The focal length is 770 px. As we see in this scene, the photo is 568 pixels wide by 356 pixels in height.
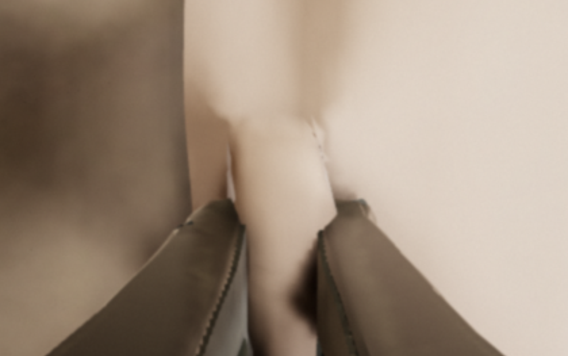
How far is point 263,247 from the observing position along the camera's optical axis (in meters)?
0.069

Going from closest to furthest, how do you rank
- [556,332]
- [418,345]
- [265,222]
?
[418,345] < [265,222] < [556,332]

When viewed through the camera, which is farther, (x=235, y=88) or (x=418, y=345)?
(x=235, y=88)

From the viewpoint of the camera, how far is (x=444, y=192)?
7.6 cm

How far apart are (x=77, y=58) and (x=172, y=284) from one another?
0.143 feet

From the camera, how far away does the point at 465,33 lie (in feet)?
0.224

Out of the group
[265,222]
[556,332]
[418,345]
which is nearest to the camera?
[418,345]

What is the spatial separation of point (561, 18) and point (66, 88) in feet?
0.182

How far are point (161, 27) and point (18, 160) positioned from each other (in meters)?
0.025

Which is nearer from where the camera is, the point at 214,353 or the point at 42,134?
the point at 214,353

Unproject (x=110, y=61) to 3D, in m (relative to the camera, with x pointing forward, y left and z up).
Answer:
(0.090, 0.020, 0.014)

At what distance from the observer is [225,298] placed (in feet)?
0.178

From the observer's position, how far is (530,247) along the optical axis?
0.082 m

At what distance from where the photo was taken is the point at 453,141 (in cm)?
7.3

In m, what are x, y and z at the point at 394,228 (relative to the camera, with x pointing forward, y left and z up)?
(0.079, -0.011, -0.005)

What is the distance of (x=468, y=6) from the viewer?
0.068 meters

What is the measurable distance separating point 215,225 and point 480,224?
2.8 cm

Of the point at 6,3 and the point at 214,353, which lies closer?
the point at 214,353

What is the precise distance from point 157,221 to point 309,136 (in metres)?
0.036

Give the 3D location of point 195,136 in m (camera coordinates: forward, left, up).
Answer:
(0.080, 0.009, 0.004)

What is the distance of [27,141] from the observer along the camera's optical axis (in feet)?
0.307

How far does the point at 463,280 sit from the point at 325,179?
0.070ft

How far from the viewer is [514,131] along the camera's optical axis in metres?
0.074
